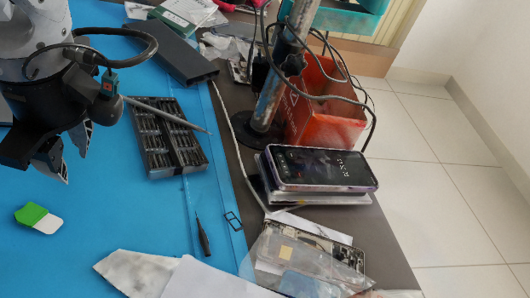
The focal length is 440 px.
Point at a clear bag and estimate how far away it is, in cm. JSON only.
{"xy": [300, 268], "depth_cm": 54.1}
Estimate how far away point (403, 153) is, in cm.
226.5
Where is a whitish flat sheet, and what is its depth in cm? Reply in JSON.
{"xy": [144, 289], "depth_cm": 46.9}
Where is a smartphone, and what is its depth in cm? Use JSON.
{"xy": [328, 171], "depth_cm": 64.5}
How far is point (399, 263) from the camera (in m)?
0.62
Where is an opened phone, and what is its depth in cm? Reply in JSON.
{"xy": [356, 254], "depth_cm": 59.9}
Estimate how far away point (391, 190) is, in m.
2.02
